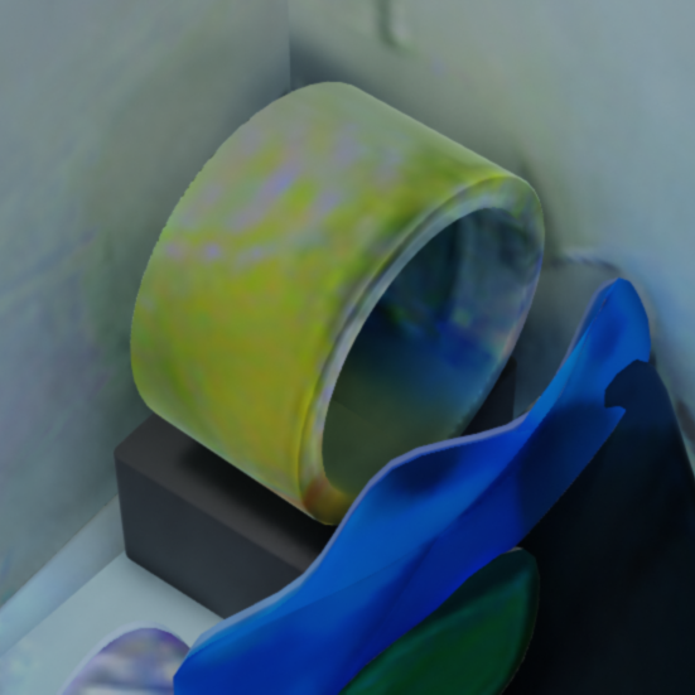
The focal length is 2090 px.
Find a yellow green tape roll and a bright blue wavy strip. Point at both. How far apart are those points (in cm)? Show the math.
Yellow green tape roll: at (302, 323), depth ≈ 41.0 cm
Bright blue wavy strip: at (453, 512), depth ≈ 42.6 cm
Difference in the image plane ≈ 4.9 cm
Depth difference = 42.6 - 41.0 = 1.6 cm
Distance = √(difference in the image plane² + depth difference²) = √(4.9² + 1.6²) = 5.2 cm
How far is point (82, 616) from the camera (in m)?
0.490
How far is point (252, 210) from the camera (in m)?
0.420
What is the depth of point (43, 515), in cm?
49.6
